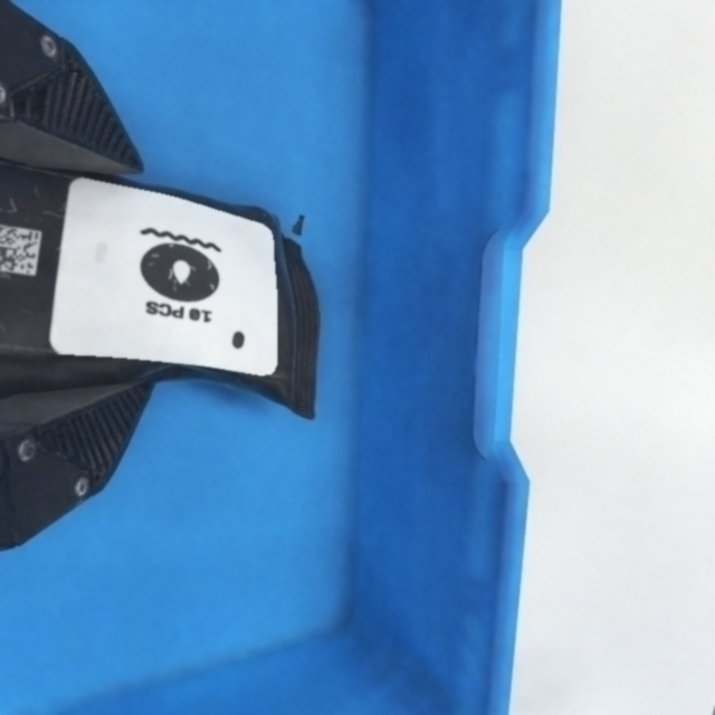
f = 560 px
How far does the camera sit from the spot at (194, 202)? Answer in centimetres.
The spot at (194, 202) sits about 18.2 centimetres away.
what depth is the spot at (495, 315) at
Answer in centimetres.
That's 19.2 centimetres.
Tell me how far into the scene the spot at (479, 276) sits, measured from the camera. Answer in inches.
Maybe 7.4 inches.
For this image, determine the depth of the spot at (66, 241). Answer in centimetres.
Somewhere near 15.7 centimetres.
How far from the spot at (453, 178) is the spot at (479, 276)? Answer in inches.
That's roughly 1.6 inches.
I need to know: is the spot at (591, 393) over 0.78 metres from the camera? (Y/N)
N
